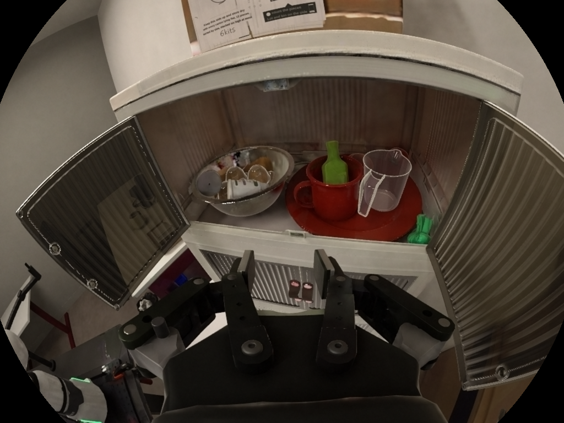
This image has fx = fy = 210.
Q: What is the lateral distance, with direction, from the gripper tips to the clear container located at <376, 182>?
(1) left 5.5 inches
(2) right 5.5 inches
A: 2
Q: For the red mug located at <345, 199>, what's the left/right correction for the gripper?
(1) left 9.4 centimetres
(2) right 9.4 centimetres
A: 2
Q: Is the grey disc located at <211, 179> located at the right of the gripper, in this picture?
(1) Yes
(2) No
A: 2
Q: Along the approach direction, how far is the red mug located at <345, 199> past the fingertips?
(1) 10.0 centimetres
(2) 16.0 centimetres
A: 2
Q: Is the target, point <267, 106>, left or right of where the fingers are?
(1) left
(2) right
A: 1
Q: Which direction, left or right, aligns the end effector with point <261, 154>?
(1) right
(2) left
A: 2
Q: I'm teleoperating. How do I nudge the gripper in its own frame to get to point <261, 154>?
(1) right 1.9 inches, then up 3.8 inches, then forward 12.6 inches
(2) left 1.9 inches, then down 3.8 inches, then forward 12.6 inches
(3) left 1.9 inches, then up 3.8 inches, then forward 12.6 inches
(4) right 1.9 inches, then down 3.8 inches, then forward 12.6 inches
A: 3
